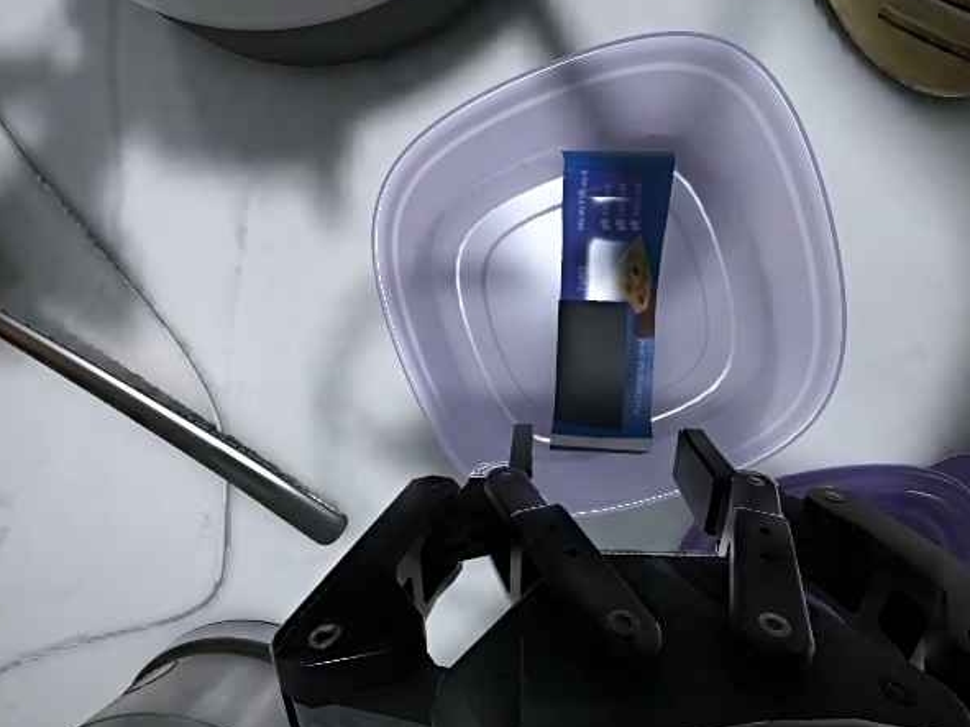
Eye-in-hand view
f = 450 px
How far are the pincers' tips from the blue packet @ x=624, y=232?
97 millimeters
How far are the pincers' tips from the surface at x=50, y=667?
380 millimeters
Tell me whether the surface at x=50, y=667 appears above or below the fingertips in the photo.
below
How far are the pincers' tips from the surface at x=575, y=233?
97 millimeters
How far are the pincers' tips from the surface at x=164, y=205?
246 millimeters
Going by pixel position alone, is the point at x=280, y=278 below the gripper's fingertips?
no
